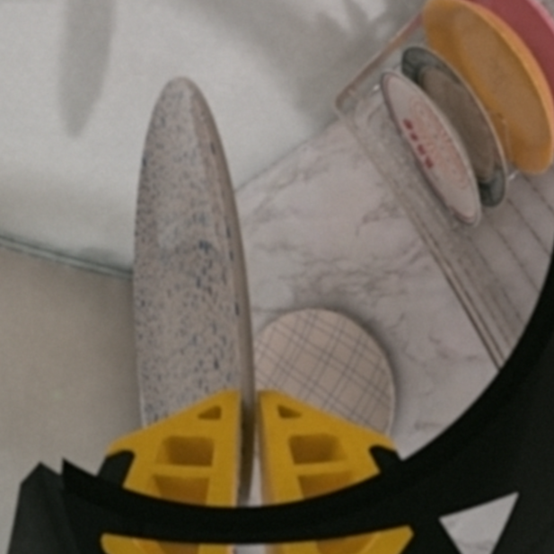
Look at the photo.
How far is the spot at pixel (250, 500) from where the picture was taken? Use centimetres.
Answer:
It's roughly 57.6 centimetres from the lens.
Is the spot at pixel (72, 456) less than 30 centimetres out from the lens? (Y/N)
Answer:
N
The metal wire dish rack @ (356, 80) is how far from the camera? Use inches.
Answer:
That's 17.0 inches.
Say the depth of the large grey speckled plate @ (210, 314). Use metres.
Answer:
The depth is 0.157 metres.
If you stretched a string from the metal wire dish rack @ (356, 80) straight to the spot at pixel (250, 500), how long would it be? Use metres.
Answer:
Straight line: 0.605 metres.
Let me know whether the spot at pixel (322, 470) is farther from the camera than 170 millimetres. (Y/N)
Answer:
N
